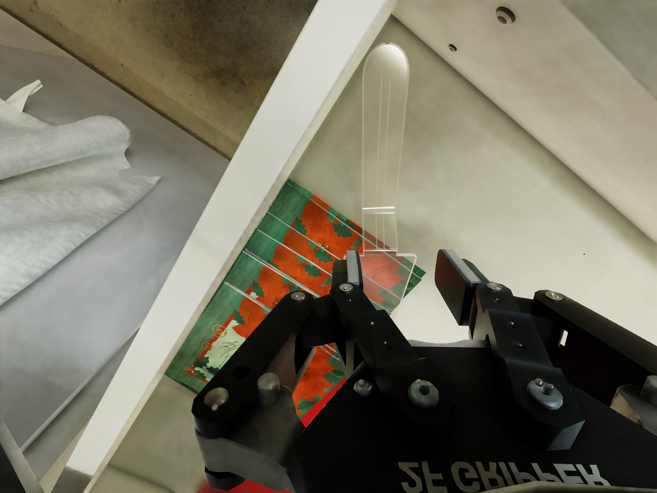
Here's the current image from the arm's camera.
Using depth, how far is the clear plastic cake server near <389, 286> from the point at <416, 173> in mm? Leave out the unit.
82
Determine the distance from the point at <158, 190> to the point at <14, 367>. (Unit: mm) Leave out the unit.
346
Distance of the clear plastic cake server near <389, 286> from camera < 500 mm? (yes/no)
Yes.
Let me know the depth of the point at <129, 273>. (Unit: mm) Leave out the unit.
343
Please tell me the depth of the point at <400, 375> as seen from the camera. (Unit: mm) Leave out the unit.
72
How far away from the viewer does the point at <608, 330> sit in mm? Leave out the unit.
97
Which of the point at <14, 367> or the point at <158, 190> is the shorter distance from the camera?
point at <14, 367>
If I drew a straight line from the point at <129, 273> to the point at <608, 330>, how long would it be in mm? Leave out the unit.
394
